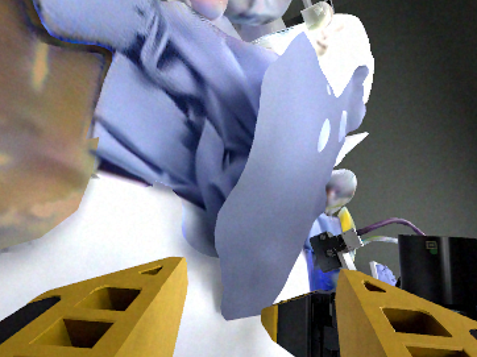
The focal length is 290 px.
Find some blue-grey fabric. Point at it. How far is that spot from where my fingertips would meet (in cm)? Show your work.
Where the fingertips would meet: at (261, 272), depth ~ 9.1 cm
Blue-grey fabric: at (285, 170), depth ~ 36.7 cm
Ahead = object depth - fingertip depth = 36.7 - 9.1 = 27.6 cm
Right of the fingertips ~ 3.6 cm
Down from the fingertips ~ -1.7 cm
Distance = sqrt(ahead**2 + right**2 + down**2) = sqrt(27.6**2 + 3.6**2 + (-1.7)**2) = 27.9 cm
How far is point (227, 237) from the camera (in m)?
0.29
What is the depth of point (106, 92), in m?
0.24
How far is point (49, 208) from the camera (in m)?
0.17
